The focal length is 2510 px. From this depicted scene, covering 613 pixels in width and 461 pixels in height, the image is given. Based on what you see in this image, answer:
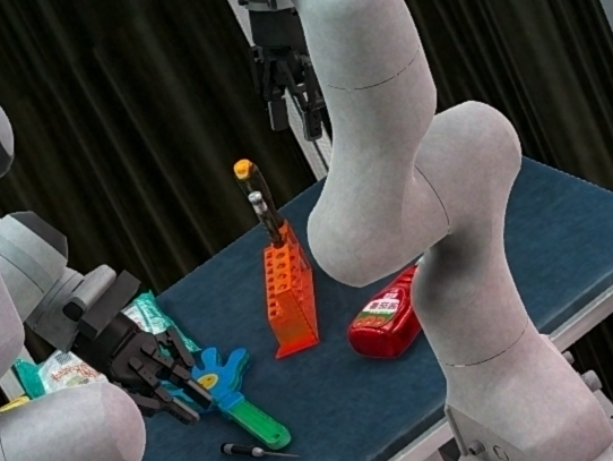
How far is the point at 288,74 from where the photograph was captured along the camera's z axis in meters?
3.020

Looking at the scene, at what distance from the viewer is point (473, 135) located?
2627mm

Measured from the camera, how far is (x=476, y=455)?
2785 mm

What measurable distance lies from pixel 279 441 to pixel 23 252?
0.383 metres

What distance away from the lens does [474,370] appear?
270.7cm

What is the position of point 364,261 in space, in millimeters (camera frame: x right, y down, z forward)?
(60, 31, 2588)

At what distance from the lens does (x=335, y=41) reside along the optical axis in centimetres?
246.2

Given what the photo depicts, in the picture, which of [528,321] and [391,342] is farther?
[391,342]

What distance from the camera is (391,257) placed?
102.38 inches

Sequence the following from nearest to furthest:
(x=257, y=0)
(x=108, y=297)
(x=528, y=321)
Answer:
1. (x=257, y=0)
2. (x=528, y=321)
3. (x=108, y=297)

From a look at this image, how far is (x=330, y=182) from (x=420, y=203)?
95 millimetres

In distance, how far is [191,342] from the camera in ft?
10.688

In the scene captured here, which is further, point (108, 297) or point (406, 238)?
point (108, 297)

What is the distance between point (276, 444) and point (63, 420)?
0.557 metres

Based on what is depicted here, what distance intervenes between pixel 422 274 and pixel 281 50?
0.445 meters

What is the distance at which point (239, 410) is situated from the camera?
308.1 centimetres

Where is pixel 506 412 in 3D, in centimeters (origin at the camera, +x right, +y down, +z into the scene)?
(21.5, 19.6, 269.8)
